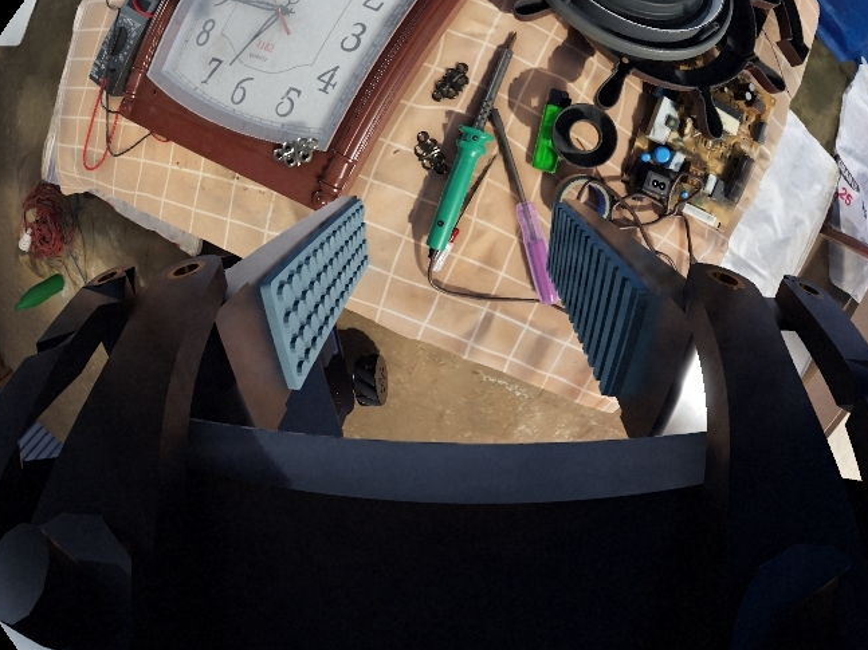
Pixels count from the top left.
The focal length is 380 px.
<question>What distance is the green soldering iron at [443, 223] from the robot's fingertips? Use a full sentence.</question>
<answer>Measured from the fingertips, the green soldering iron at [443, 223] is 223 millimeters away.</answer>
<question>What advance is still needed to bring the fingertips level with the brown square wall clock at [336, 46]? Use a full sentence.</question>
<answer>Depth-wise, along the approach, the brown square wall clock at [336, 46] lies in front of the fingers by 219 millimeters.</answer>
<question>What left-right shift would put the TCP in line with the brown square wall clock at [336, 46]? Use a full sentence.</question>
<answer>To be in line with the brown square wall clock at [336, 46], the fingertips should slide 106 millimeters left.</answer>
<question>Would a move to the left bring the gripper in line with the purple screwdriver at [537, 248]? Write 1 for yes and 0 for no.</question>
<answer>0</answer>
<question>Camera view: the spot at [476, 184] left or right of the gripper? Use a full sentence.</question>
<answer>In this image, the spot at [476, 184] sits on the gripper's right.</answer>
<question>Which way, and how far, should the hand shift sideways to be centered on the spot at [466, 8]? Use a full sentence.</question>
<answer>The side-to-side move that centers the gripper on the spot at [466, 8] is 3 millimeters right.</answer>
